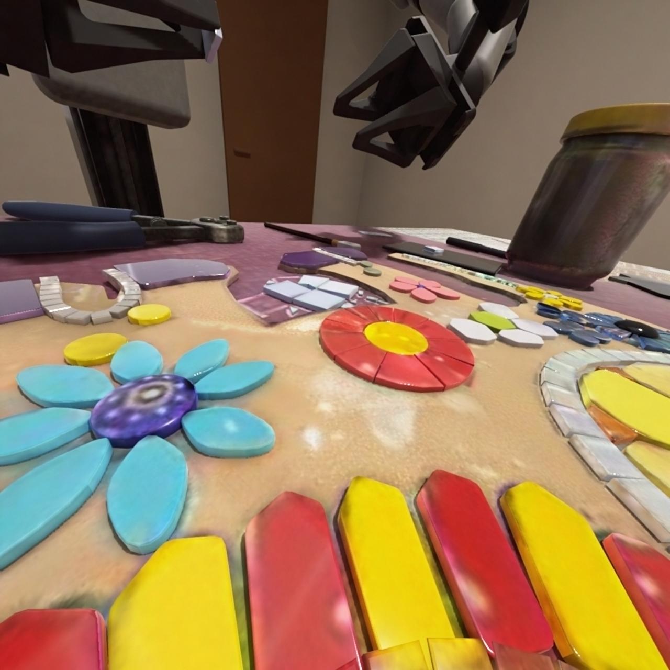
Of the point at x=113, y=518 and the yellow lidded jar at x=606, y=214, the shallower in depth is the point at x=113, y=518.
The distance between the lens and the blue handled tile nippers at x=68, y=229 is 15.5 cm.
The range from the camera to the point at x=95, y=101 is 32.7 cm.
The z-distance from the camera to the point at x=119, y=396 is 5.7 cm.
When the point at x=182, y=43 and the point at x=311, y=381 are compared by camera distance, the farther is the point at x=182, y=43.
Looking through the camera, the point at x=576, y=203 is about 22.2 cm away.
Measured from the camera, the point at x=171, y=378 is 6.4 cm away.
